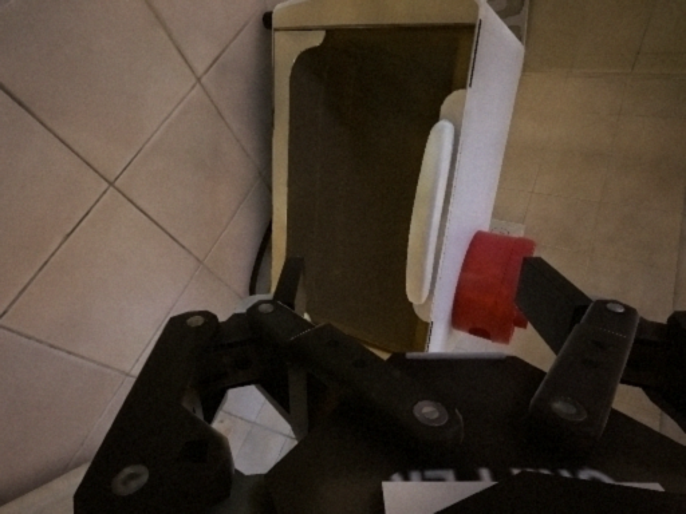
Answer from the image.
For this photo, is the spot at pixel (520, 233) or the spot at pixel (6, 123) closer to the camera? spot at pixel (6, 123)
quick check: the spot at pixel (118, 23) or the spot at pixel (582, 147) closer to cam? spot at pixel (118, 23)
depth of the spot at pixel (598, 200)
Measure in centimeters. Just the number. 70.0
